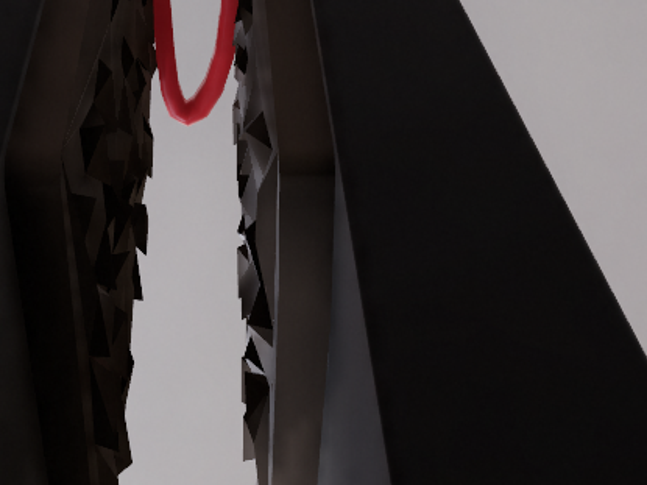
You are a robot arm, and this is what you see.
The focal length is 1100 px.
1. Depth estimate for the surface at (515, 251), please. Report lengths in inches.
Approximately 1.3 in
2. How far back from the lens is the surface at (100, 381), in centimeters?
Approximately 4.7 cm
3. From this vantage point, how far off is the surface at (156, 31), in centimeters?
Approximately 8.0 cm
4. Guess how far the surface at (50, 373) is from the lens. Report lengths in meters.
Approximately 0.043 m
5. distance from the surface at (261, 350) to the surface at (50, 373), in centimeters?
Approximately 0.9 cm
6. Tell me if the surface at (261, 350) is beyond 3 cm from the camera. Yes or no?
Yes
